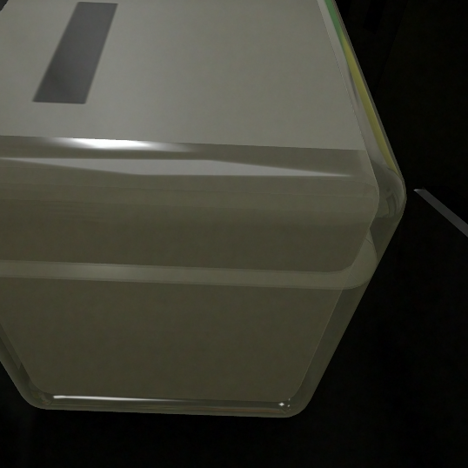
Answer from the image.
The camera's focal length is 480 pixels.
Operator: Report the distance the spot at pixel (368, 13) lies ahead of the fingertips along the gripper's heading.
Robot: 5.4 centimetres
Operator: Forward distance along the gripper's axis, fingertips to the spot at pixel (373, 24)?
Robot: 5.2 centimetres
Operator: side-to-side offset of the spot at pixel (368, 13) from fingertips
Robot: right 4.1 centimetres
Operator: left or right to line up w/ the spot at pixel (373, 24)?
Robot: right
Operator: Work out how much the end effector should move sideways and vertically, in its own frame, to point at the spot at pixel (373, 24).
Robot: right 4.2 centimetres, up 2.9 centimetres
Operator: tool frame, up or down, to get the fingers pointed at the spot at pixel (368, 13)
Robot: up
